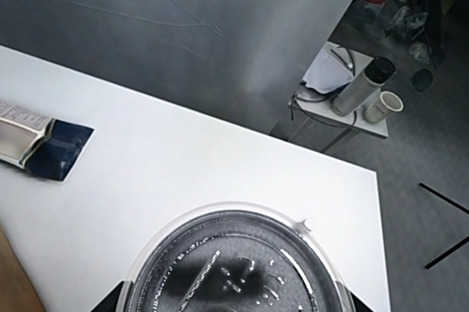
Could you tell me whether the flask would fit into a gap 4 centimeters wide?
No
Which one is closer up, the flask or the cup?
The flask
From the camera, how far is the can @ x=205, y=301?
7.5 centimeters
